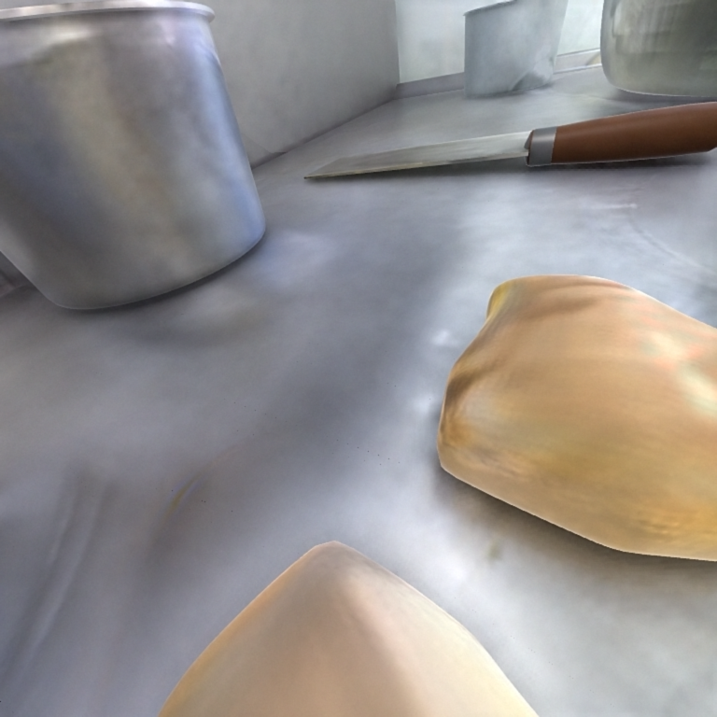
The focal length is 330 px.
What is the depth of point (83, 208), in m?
0.141
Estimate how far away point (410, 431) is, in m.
0.090
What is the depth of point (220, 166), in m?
0.170
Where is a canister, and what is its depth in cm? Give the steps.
Pixel: (495, 54)
Edge pixels: (465, 48), (558, 47)
Span in pixels = √((558 - 465)² + (48 - 47)²) = 93 px
Real span ≈ 14.0 cm
Depth = focal length · real span / span in pixels = 330 · 14.0 / 93 = 49.7 cm
